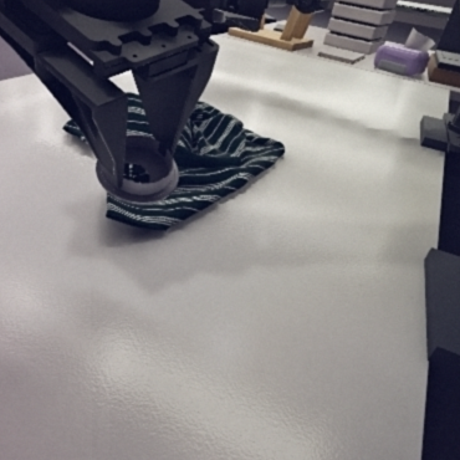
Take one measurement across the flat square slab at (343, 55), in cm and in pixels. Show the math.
Actual size ≈ 11.7 cm
Opposite edges: (321, 50), (360, 59)
Size in pixels = sqrt((360 - 321)^2 + (59 - 50)^2) = 40 px
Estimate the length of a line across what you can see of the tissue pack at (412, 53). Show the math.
Actual size ≈ 12.5 cm
Opposite edges: (385, 44), (429, 59)
Size in pixels = sqrt((429 - 385)^2 + (59 - 44)^2) = 46 px
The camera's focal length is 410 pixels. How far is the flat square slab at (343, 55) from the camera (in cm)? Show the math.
Depth = focal length * actual size / size in pixels = 410 * 11.7 / 40 = 119.9 cm
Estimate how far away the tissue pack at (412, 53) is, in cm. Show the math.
Depth = focal length * actual size / size in pixels = 410 * 12.5 / 46 = 111.4 cm
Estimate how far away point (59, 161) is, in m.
0.495
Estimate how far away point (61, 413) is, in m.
0.240
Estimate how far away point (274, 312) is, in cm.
32.9
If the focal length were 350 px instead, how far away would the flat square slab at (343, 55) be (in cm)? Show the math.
Depth = focal length * actual size / size in pixels = 350 * 11.7 / 40 = 102.4 cm
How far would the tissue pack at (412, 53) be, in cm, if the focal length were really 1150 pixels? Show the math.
Depth = focal length * actual size / size in pixels = 1150 * 12.5 / 46 = 312.5 cm
